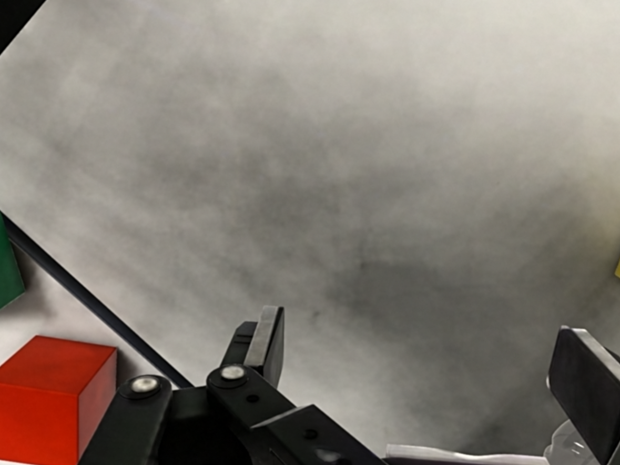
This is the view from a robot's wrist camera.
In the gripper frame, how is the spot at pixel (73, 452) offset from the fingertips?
165 mm left / 107 mm down / 52 mm forward

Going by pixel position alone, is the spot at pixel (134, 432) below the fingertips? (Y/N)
Y

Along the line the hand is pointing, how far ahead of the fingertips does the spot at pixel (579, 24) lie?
Around 110 mm

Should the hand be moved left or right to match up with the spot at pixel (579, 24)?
Right

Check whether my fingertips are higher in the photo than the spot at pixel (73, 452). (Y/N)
Y

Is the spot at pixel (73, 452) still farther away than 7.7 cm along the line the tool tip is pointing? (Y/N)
N

